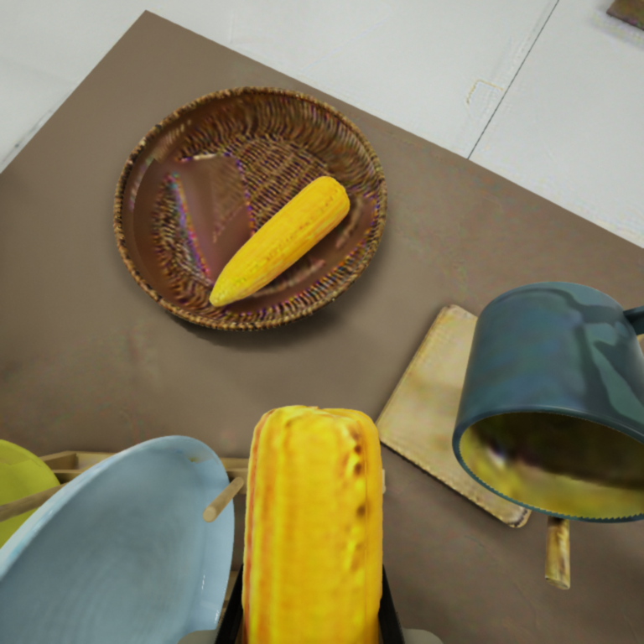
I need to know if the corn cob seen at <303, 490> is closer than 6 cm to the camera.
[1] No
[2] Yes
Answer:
1
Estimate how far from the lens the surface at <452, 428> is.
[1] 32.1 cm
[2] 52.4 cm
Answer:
1
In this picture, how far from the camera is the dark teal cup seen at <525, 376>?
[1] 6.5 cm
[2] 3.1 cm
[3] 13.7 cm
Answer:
3
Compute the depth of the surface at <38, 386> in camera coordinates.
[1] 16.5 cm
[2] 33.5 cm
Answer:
2
